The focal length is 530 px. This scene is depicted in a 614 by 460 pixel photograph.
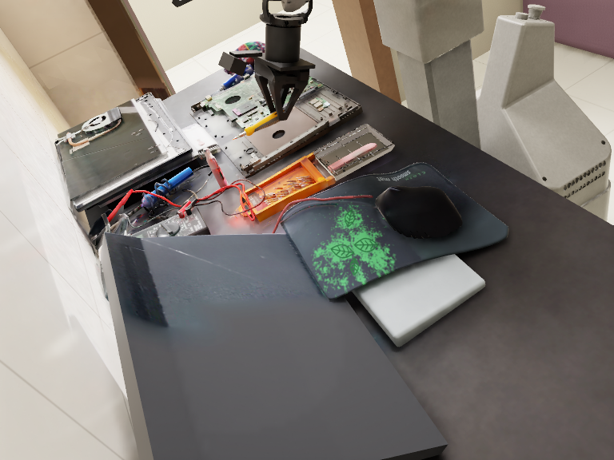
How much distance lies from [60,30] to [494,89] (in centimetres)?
127.2

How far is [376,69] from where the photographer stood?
2200 mm

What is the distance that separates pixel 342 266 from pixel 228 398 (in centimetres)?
25.3

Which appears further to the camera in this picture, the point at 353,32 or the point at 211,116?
the point at 353,32

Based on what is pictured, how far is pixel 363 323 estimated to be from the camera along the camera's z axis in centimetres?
61.1

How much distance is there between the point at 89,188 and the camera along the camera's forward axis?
95.6 centimetres

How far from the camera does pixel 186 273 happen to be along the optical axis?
0.602 meters

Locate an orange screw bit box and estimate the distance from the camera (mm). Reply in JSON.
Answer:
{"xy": [293, 187], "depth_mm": 864}

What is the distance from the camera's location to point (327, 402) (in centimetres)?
49.0

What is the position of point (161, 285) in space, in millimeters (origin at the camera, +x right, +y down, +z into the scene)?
(-157, 60, 573)

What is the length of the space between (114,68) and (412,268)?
1436mm

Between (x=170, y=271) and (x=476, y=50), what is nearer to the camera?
(x=170, y=271)

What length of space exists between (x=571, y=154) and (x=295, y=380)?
3.426ft

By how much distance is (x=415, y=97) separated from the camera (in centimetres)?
122.9

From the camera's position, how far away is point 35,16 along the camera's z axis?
61.21 inches

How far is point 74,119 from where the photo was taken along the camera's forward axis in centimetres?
174.9

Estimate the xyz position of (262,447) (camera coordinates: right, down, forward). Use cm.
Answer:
(-3.6, 17.6, 42.8)

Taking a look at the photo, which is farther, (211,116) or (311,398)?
(211,116)
